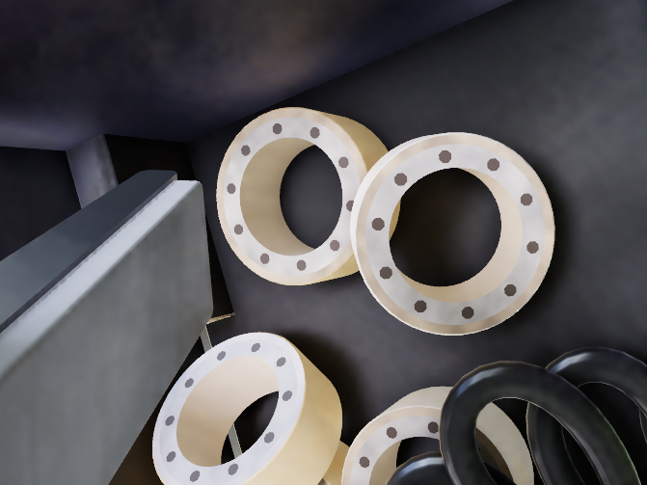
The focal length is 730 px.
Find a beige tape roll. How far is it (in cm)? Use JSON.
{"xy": [499, 170], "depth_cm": 14.5}
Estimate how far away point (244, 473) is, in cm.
15.2
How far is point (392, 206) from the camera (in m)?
0.143
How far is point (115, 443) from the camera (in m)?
0.063
